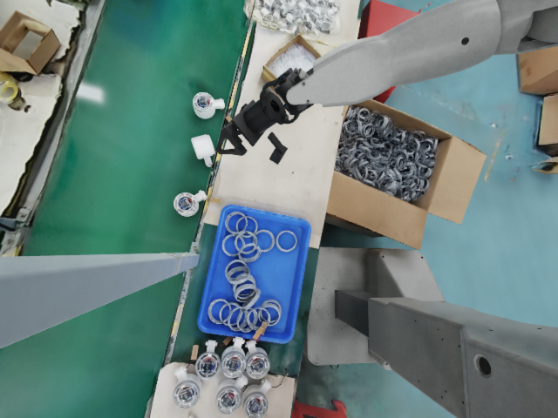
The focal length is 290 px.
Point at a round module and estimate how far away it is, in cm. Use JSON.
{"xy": [230, 401], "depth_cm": 67.5}
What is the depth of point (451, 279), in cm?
165.9
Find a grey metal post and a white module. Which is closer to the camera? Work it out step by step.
Grey metal post: pixel (41, 291), depth ≈ 12.6 cm
White module: pixel (202, 148), depth ≈ 75.0 cm
Comparison: 12.6 < 75.0
Answer: grey metal post
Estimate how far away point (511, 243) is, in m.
1.759
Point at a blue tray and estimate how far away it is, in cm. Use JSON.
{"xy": [278, 268], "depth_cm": 78.8}
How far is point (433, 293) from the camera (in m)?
1.124
